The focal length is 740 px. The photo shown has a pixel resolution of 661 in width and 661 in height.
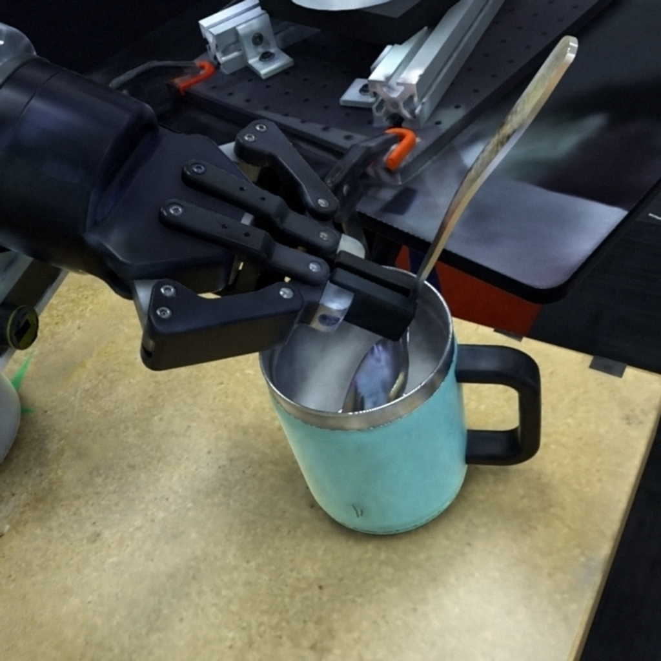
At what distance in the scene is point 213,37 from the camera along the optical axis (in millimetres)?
678

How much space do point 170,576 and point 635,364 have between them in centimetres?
108.7

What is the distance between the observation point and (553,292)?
46.4 cm

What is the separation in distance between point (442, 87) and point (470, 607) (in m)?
0.415

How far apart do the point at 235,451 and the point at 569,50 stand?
301mm

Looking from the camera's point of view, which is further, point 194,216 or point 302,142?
point 302,142

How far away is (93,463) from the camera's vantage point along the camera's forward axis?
453mm

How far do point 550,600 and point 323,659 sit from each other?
0.110 metres

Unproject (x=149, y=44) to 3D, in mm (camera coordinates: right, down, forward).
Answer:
(-201, -318, 816)

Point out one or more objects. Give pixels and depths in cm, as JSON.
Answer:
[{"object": "metal serving spoon", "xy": [519, 124], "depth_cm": 22.4}]

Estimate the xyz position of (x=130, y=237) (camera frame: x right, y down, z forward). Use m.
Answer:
(-0.074, -0.034, 0.270)

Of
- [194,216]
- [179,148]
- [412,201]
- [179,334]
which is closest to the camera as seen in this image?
[179,334]

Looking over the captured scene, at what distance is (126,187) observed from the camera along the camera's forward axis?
282mm

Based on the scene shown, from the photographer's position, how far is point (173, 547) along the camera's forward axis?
0.403m

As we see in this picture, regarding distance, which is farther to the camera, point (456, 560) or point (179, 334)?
point (456, 560)

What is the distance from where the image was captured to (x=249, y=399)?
0.461 metres

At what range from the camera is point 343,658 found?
346 mm

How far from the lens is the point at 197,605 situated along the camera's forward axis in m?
0.378
